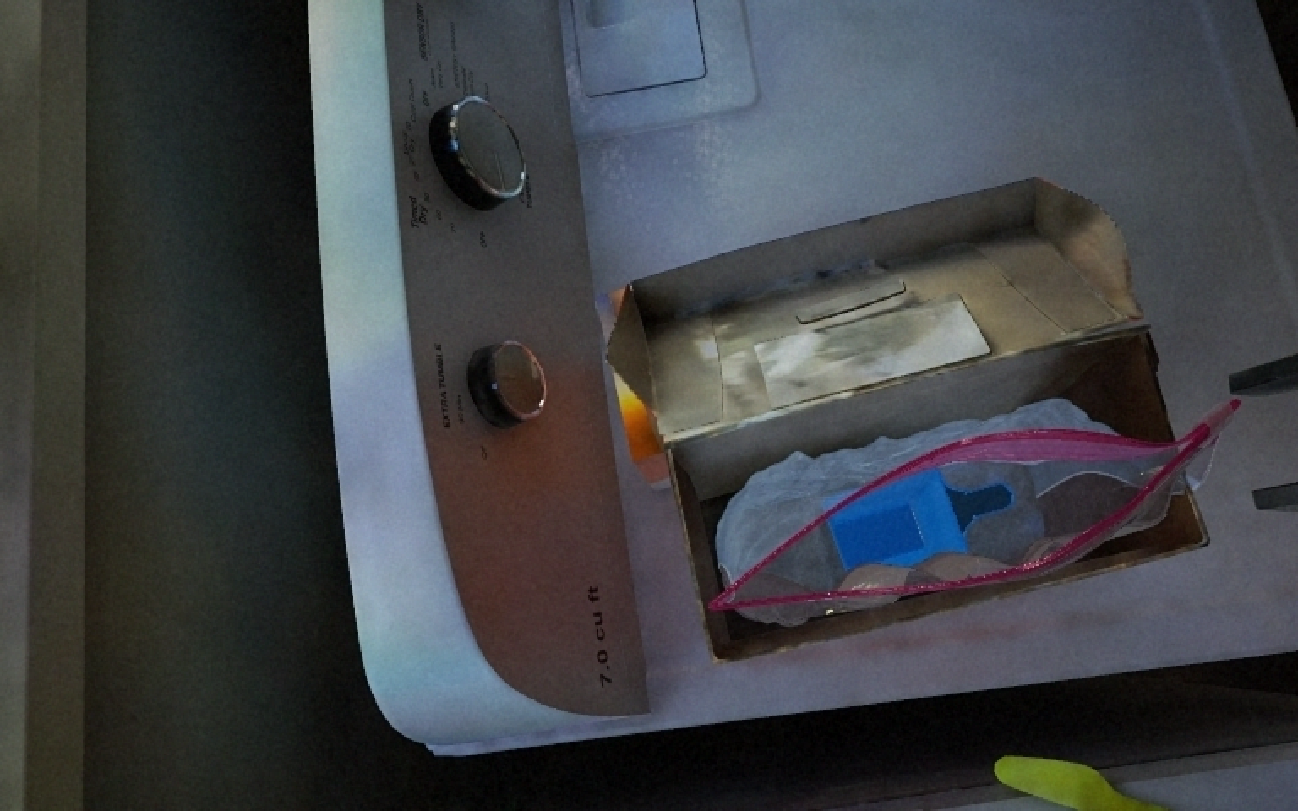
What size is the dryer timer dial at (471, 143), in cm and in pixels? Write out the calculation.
Physical span ≈ 6.6 cm
Endpoints: (449, 104), (505, 201)
Apparent span = sqrt((505 - 449)^2 + (201 - 104)^2) = 112 px
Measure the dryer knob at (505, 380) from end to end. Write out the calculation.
Physical span ≈ 4.9 cm
Endpoints: (493, 344), (519, 423)
Apparent span = sqrt((519 - 493)^2 + (423 - 344)^2) = 83 px
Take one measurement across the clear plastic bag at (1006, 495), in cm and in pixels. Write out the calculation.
Physical span ≈ 23.1 cm
Endpoints: (716, 555), (1215, 452)
Apparent span = sqrt((1215 - 716)^2 + (555 - 452)^2) = 510 px
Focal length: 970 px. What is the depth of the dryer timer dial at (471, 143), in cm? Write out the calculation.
Distance from the camera = focal length * physical span / apparent span = 970 * 6.6 / 112 = 57.2 cm
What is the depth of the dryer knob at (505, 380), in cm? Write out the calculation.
Distance from the camera = focal length * physical span / apparent span = 970 * 4.9 / 83 = 57.3 cm
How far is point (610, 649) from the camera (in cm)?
61.7
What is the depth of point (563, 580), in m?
0.596
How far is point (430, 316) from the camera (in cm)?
55.9
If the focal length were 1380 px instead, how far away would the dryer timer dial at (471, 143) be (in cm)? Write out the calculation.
Distance from the camera = focal length * physical span / apparent span = 1380 * 6.6 / 112 = 81.3 cm
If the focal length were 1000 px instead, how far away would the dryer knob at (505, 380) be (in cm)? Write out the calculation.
Distance from the camera = focal length * physical span / apparent span = 1000 * 4.9 / 83 = 59.0 cm
